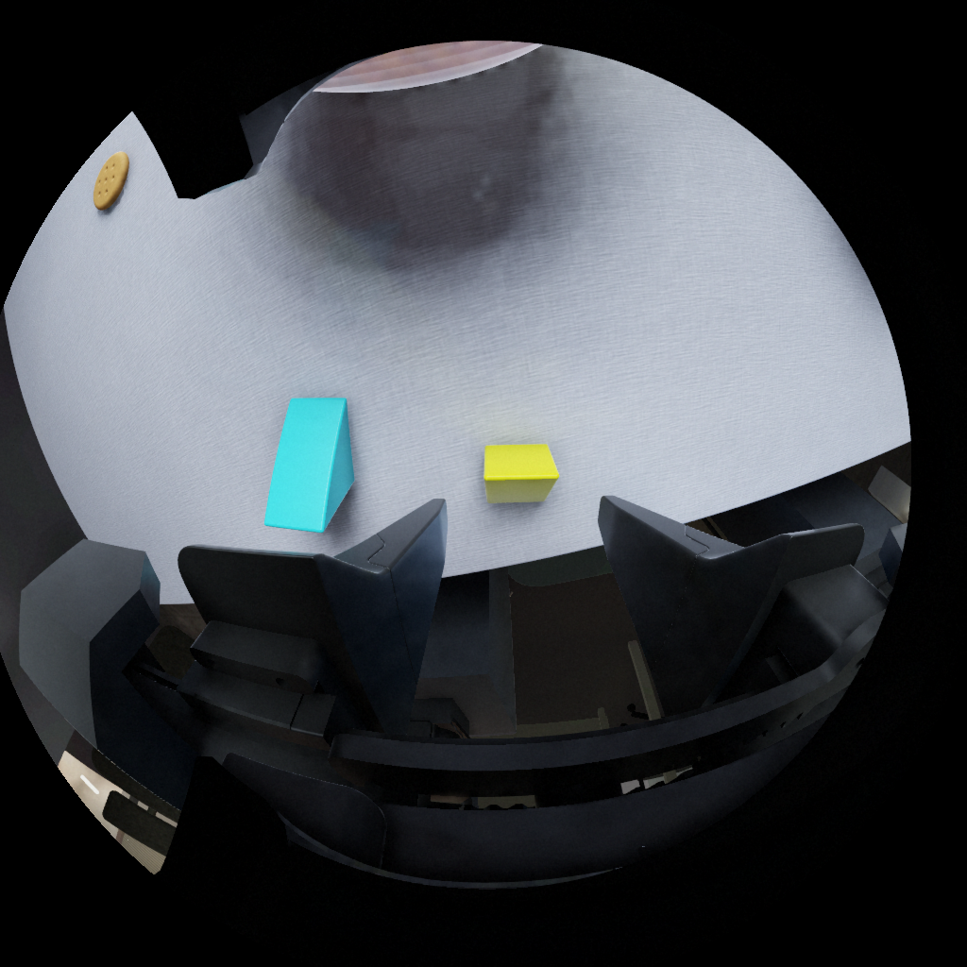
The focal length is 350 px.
Prompt: Is the point at <735, 209> to the gripper's left or to its right?
[1] left
[2] right
Response: [2]

Prompt: how far is the point at <405, 209> away from the gripper tips
[1] 6.6 cm
[2] 12.1 cm
[3] 22.3 cm
[4] 3.6 cm
Response: [2]

Prompt: How much distance separates the camera from the yellow triangular block at <527, 474>?
[1] 12.5 cm
[2] 20.9 cm
Response: [1]

Prompt: The gripper should point straight at the point at <232, 337>. How far must it move in each in-plane direction?
[1] 12.9 cm to the left and 6.7 cm down
[2] 12.9 cm to the right and 6.7 cm down
[3] 12.9 cm to the right and 6.7 cm up
[4] 12.9 cm to the left and 6.7 cm up
Response: [4]

